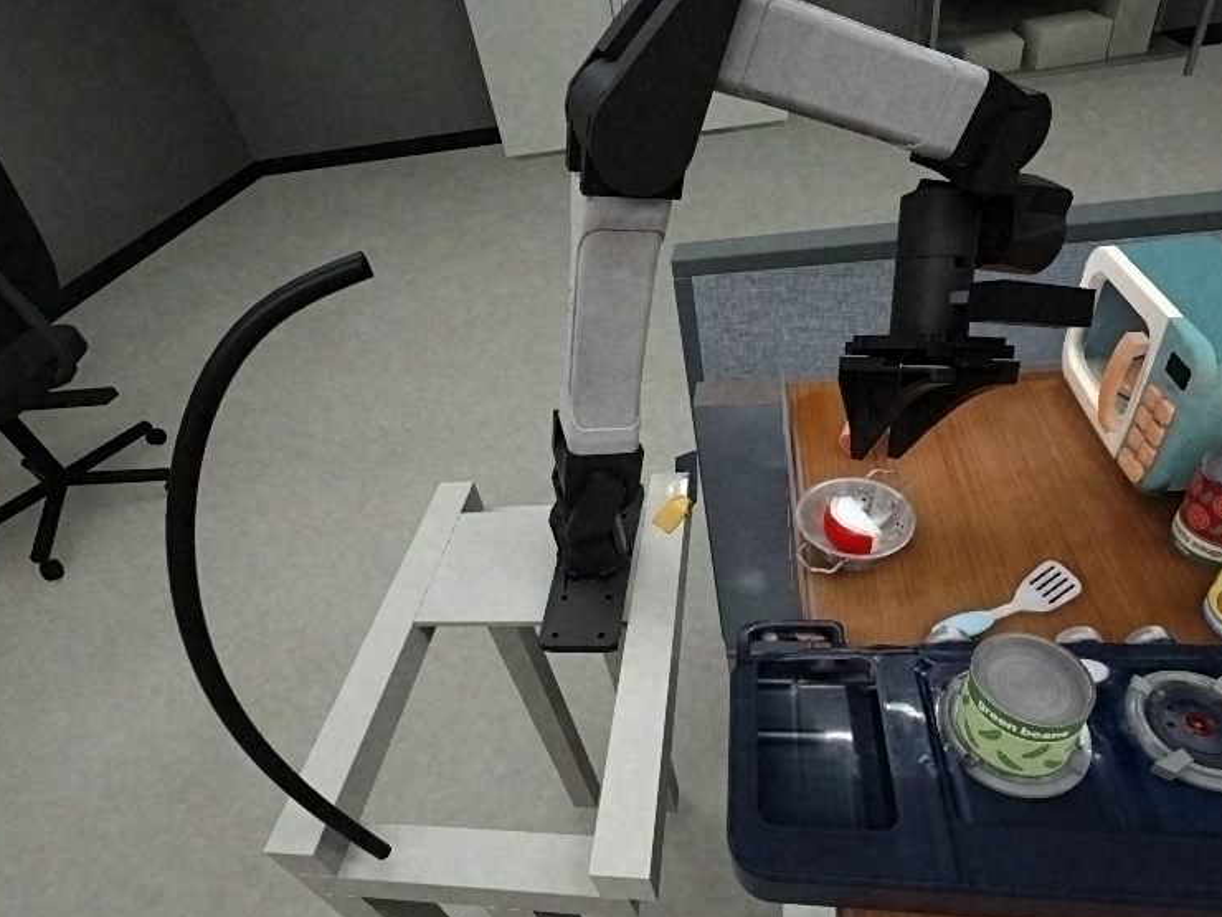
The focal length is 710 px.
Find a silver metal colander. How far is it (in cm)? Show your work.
Pixel: (811, 509)
Edge pixels: (799, 530), (914, 512)
Apparent size = √((914 - 799)² + (530 - 512)²) = 116 px
Real size ≈ 9.8 cm
Distance = focal length × real size / apparent size = 710 × 9.8 / 116 = 60.0 cm
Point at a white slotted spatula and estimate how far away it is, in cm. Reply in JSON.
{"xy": [965, 620], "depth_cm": 54.4}
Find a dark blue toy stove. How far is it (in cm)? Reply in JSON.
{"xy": [1165, 765], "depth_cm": 40.6}
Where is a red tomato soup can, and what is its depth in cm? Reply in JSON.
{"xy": [1209, 537], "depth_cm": 54.5}
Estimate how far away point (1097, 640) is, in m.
0.489
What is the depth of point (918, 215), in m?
0.517
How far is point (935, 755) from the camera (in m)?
0.438
